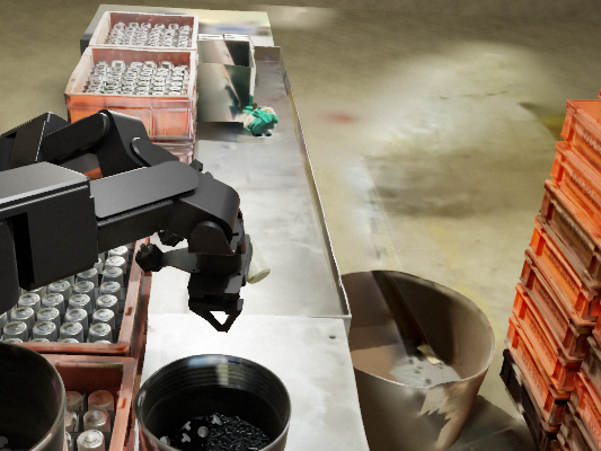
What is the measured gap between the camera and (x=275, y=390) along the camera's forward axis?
1159 millimetres

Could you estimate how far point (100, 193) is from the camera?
0.812 m

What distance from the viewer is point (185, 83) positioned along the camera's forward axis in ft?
6.803

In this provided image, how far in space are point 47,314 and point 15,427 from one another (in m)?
0.306

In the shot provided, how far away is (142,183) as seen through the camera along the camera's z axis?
851 millimetres

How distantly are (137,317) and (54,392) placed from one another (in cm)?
50.4

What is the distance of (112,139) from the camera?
3.587 ft

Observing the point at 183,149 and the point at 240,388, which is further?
the point at 183,149

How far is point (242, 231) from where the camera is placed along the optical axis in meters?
0.953

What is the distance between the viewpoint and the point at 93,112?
187.3 centimetres

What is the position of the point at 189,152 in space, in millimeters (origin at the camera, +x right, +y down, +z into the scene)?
(-274, -180, 1932)

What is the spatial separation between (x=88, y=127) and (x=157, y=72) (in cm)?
108.5

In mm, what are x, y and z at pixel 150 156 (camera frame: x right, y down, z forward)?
(-210, -97, 1091)

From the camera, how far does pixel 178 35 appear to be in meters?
2.493

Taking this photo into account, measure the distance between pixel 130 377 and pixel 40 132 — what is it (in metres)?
0.417

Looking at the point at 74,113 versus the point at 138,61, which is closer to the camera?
the point at 74,113

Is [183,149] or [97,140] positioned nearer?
[97,140]

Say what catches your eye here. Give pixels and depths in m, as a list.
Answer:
- small cylindrical containers (142, 32): 2.444 m
- bucket (270, 405): 1.187 m
- red crate (173, 114): 1.895 m
